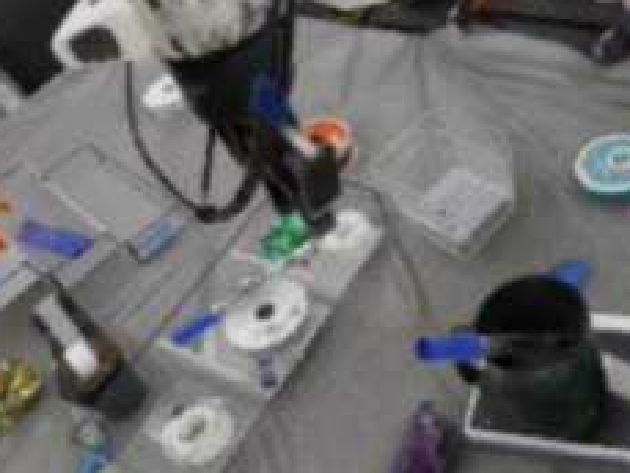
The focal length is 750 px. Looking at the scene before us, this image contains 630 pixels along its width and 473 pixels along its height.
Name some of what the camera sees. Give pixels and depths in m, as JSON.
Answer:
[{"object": "clear container", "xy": [444, 152], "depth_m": 0.754}]

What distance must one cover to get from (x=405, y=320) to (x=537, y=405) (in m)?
0.213

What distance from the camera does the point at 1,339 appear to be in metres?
0.937

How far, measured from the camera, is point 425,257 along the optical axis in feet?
2.436

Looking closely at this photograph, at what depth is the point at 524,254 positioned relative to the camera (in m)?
0.694

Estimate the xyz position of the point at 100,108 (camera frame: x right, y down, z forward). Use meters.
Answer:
(-0.325, -0.202, 1.227)

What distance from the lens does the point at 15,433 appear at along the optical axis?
826 mm

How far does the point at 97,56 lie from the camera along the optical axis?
0.464 metres

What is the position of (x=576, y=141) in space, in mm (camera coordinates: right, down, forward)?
(279, -100, 759)

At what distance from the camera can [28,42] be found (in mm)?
1950

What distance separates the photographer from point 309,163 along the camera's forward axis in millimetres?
478

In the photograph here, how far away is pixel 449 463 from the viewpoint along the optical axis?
59.5 cm
